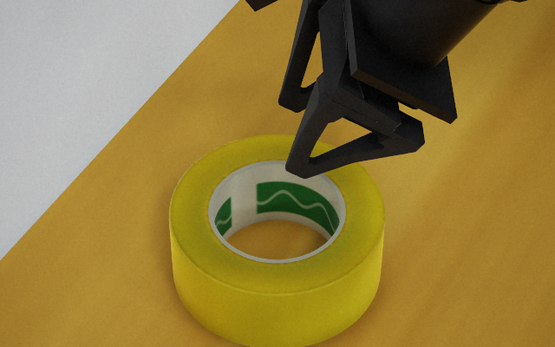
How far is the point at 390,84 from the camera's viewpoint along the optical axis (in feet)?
2.48

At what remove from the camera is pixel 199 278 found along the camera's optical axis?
0.86 metres

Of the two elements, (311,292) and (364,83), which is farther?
(311,292)

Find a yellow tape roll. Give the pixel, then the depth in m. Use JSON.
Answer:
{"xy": [297, 310], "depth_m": 0.857}

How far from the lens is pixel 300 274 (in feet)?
2.81

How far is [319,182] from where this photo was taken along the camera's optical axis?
0.91 m

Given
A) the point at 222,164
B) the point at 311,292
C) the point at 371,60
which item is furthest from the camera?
the point at 222,164

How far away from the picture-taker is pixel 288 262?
2.827 feet

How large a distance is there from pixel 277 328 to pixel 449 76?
184 mm

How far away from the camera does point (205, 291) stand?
0.87 m

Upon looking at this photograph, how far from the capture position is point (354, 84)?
769 mm

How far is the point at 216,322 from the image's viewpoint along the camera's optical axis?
88.1cm

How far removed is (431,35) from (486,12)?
0.03 metres

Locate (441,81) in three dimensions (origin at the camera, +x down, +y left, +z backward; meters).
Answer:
(-0.049, -0.087, -0.788)

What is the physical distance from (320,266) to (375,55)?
0.15 m

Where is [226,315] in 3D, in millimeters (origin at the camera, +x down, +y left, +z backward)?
(83, 30, -870)

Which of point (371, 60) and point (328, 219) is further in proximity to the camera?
point (328, 219)

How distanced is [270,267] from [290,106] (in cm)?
9.5
